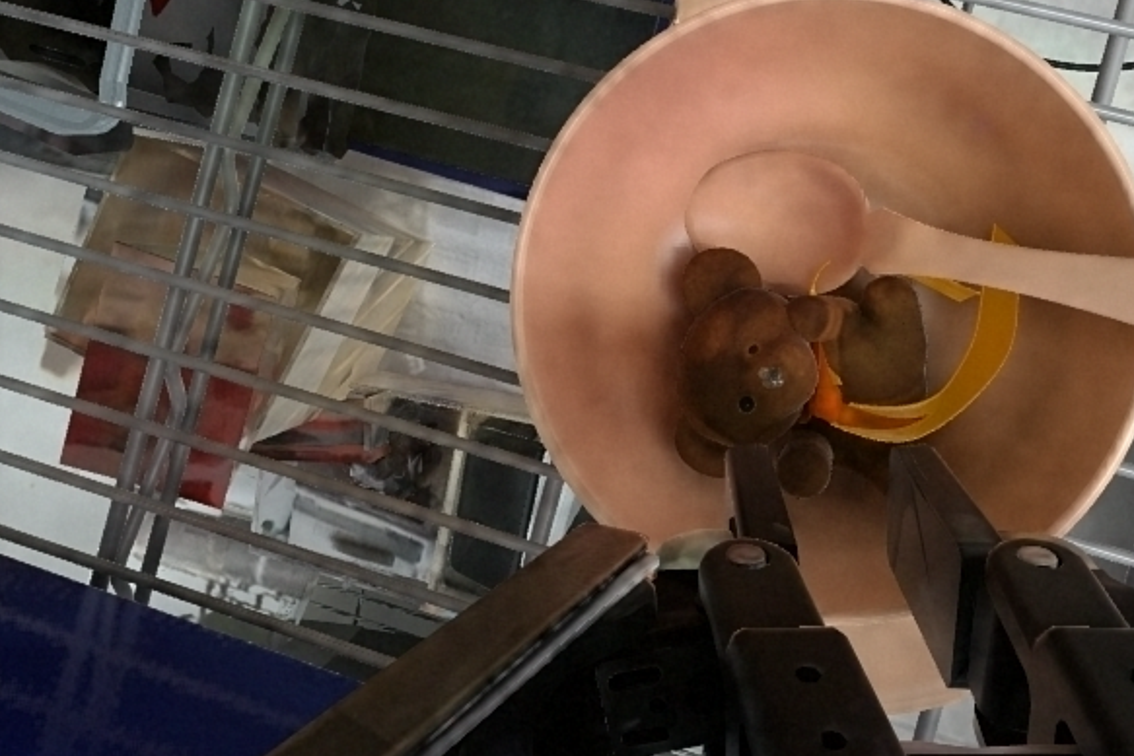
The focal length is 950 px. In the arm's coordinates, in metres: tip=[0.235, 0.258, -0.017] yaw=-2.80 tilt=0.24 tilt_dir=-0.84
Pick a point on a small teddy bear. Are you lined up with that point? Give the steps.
Small teddy bear: at (749, 364)
Going straight down, the gripper lands at: (815, 474)
Offset right in the image: about -0.013 m
Offset up in the image: about 0.021 m
Image right, in the arm's axes = (cos(yaw), sin(yaw)) = (cos(-2.80), sin(-2.80)) = (-0.942, -0.335)
Image up, in the arm's axes = (-sin(yaw), cos(yaw)) = (0.335, -0.942)
Move = offset right * image right + offset up * image up = -0.013 * (-0.942, -0.335) + 0.021 * (0.335, -0.942) = (0.019, -0.015) m
Goal = tip + move = (0.235, 0.258) + (0.019, -0.015) = (0.254, 0.243) m
Length of the move = sqrt(0.019^2 + (-0.015)^2) = 0.024 m
Lined up (within 0.02 m)? 0.024 >= 0.02, so no
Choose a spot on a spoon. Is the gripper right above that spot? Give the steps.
Spoon: at (808, 197)
Going straight down, the gripper lands at: (815, 474)
Offset right in the image: about 0.002 m
Offset up in the image: about 0.059 m
Image right, in the arm's axes = (cos(yaw), sin(yaw)) = (cos(-2.80), sin(-2.80)) = (-0.942, -0.335)
Image up, in the arm's axes = (-sin(yaw), cos(yaw)) = (0.335, -0.942)
Move = offset right * image right + offset up * image up = 0.002 * (-0.942, -0.335) + 0.059 * (0.335, -0.942) = (0.018, -0.056) m
Goal = tip + move = (0.235, 0.258) + (0.018, -0.056) = (0.253, 0.202) m
Length of the move = sqrt(0.018^2 + (-0.056)^2) = 0.059 m
Lined up (within 0.02 m)? 0.059 >= 0.02, so no
